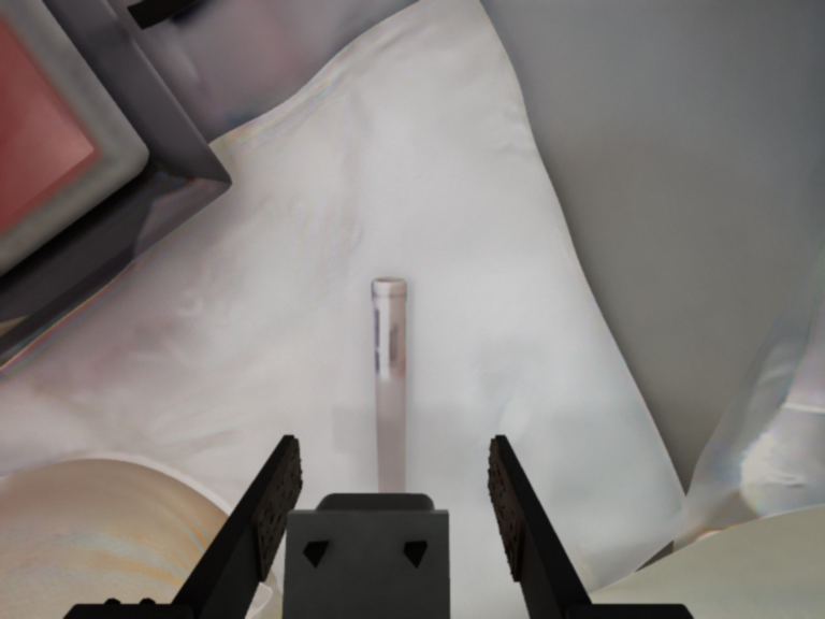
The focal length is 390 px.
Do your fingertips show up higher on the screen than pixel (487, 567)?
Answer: Yes.
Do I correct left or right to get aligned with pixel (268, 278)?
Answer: left
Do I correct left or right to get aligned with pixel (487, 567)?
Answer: right
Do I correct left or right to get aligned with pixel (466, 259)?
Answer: right
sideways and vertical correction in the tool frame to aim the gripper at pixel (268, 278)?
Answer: Move 59mm left and 73mm up.
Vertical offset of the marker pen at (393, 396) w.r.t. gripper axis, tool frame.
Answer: Should be 21mm up.
